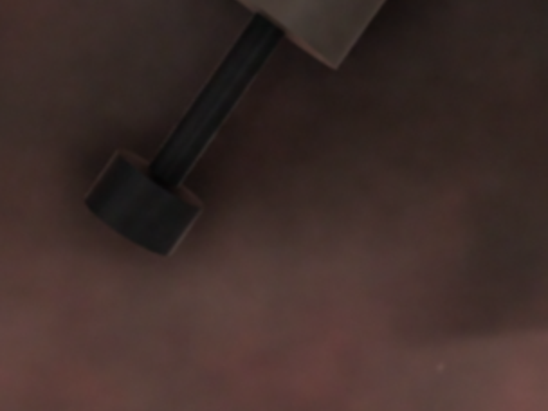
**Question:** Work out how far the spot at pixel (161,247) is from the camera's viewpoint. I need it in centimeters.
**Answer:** Its depth is about 12.9 centimetres.

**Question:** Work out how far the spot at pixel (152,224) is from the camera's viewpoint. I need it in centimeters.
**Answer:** Its depth is about 12.6 centimetres.

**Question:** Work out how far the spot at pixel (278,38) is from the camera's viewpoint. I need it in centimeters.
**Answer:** Its depth is about 12.8 centimetres.

